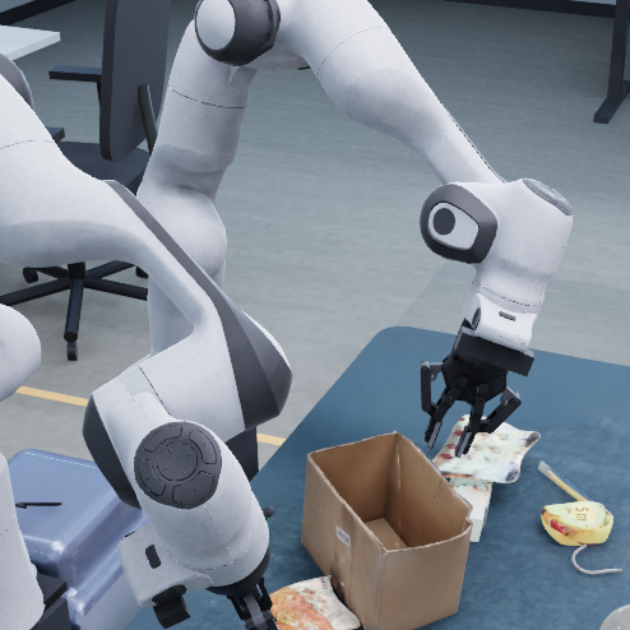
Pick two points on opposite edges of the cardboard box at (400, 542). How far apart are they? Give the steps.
Actual size ≈ 27.5 cm
Opposite edges: (330, 447), (453, 614)
Size in pixels = √((453 − 330)² + (614 − 447)²) = 207 px
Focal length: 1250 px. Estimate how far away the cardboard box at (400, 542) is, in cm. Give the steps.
Distance from the camera = focal length × actual size / size in pixels = 1250 × 27.5 / 207 = 166.1 cm
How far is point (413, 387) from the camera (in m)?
2.09
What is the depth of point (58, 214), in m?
1.07
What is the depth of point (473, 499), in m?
1.75
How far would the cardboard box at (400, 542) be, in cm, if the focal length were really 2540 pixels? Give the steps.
Distance from the camera = focal length × actual size / size in pixels = 2540 × 27.5 / 207 = 337.4 cm
